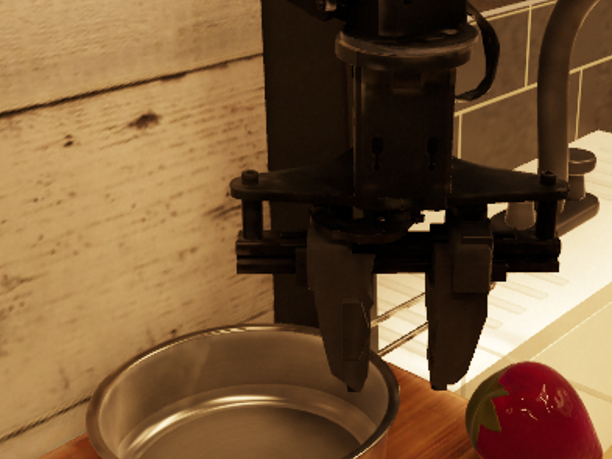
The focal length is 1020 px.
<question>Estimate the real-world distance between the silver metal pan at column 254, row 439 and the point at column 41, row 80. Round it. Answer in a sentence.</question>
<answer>The distance is about 14 centimetres.</answer>
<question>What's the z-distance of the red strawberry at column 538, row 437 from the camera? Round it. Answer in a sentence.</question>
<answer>The camera is 31 centimetres from the red strawberry at column 538, row 437.</answer>
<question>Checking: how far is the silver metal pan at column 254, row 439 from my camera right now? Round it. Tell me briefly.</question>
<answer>Depth: 36 centimetres.</answer>
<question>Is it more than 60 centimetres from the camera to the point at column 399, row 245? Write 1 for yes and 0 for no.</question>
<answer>0</answer>
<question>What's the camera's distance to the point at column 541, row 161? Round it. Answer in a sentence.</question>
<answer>I'd estimate 51 centimetres.</answer>
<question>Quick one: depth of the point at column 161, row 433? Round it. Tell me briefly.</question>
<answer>Depth: 36 centimetres.</answer>
